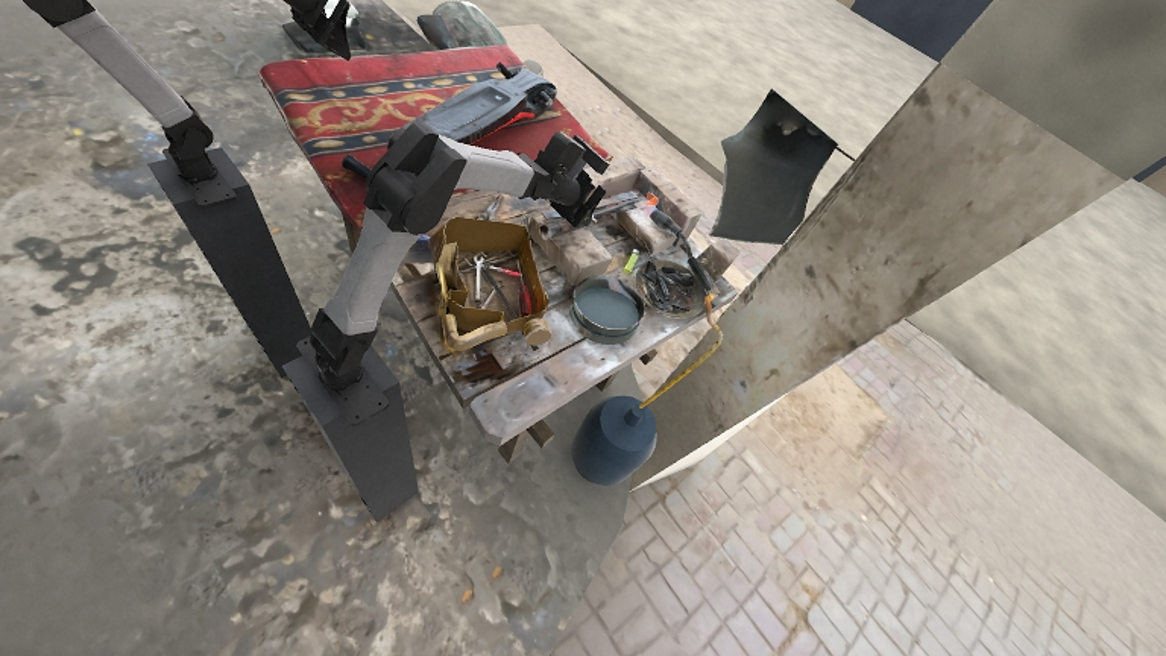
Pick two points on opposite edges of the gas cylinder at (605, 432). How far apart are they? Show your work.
True span ≈ 22.0 cm
Opposite edges: (587, 414), (638, 465)
Span in the image = √((638 − 587)² + (465 − 414)²) = 72 px
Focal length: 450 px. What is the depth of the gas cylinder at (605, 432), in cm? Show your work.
Depth = focal length × true span / span in the image = 450 × 22.0 / 72 = 137.5 cm
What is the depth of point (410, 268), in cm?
97.5
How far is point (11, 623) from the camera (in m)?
1.07
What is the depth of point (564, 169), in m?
0.84
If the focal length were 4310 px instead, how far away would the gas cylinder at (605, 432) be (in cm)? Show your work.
Depth = focal length × true span / span in the image = 4310 × 22.0 / 72 = 1316.9 cm
